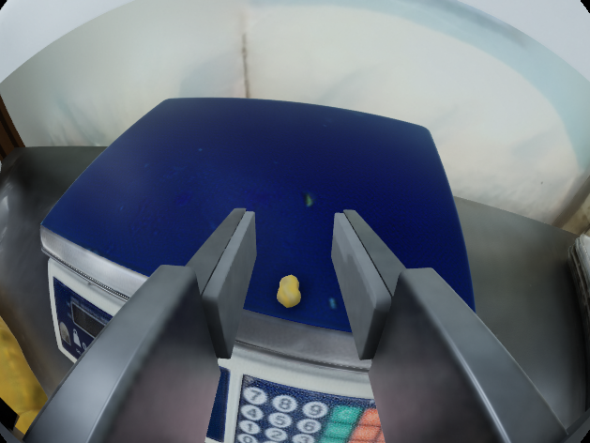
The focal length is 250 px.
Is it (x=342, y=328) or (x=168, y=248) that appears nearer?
(x=342, y=328)

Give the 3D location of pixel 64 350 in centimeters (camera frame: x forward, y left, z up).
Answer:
(14.3, 22.2, -12.4)

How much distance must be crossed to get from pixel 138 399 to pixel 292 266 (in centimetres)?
10.6

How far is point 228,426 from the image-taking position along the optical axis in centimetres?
11.9

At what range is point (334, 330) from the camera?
4.05 inches

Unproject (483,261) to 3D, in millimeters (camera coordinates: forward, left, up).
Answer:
(253, -241, -51)

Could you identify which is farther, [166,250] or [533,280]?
[533,280]

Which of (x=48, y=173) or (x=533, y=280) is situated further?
(x=48, y=173)

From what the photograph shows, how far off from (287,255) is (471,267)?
25.4 centimetres

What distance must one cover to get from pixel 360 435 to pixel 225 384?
8.7 centimetres

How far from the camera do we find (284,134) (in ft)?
0.655

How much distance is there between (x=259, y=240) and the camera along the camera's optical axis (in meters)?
0.131

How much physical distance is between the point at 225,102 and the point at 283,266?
0.207 meters

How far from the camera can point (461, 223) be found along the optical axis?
0.959ft

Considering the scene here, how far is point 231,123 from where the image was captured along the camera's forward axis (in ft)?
0.698

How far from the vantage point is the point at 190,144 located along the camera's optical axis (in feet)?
0.628

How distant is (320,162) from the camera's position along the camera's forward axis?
0.176m
